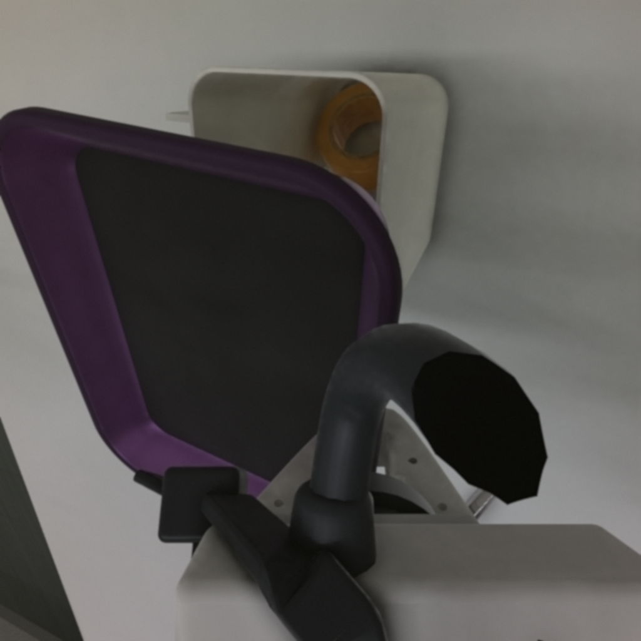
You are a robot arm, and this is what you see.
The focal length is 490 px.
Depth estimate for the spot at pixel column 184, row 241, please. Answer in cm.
It's roughly 10.0 cm from the lens.

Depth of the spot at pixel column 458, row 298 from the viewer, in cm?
That's 25.1 cm.

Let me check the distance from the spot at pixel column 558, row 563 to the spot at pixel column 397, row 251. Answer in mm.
I get 144 mm.

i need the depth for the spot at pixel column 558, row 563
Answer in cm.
I'd say 3.0 cm.

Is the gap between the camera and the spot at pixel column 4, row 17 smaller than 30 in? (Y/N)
Y

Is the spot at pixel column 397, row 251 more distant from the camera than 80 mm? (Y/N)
Y

